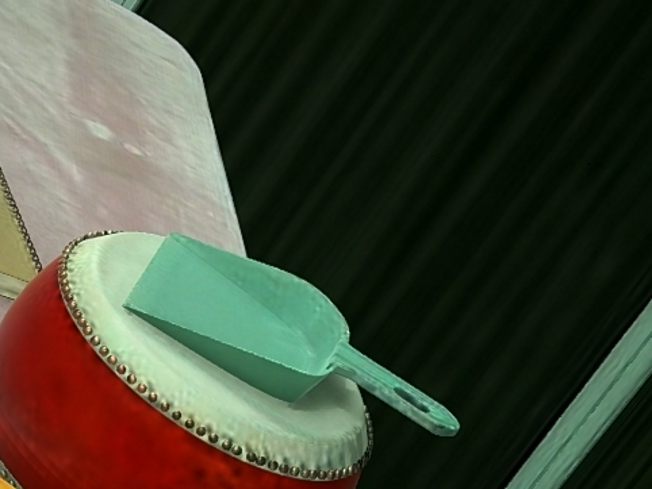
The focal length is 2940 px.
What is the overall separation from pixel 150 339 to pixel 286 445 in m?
0.096

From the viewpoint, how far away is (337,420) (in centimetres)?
171.1

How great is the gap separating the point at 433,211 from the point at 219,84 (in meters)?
0.233

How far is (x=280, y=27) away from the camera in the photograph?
267.9cm

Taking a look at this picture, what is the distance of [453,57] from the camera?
2682 millimetres

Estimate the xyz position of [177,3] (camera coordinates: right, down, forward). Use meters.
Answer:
(-0.135, -0.220, 2.675)

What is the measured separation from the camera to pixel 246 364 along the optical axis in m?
1.668

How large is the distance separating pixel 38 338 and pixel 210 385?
0.103 meters

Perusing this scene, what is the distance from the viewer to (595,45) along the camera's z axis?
8.761 feet

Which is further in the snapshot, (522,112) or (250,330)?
(522,112)

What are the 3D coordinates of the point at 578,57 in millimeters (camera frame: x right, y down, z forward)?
(230, -170, 2676)

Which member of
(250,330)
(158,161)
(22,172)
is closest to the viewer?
(250,330)

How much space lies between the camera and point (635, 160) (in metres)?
2.712

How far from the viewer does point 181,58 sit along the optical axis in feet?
7.986

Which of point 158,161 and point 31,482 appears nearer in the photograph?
point 31,482

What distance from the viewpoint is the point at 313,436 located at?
1674 millimetres

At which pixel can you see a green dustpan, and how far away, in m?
(244, 312), 1.755 m

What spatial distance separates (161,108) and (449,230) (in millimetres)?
506
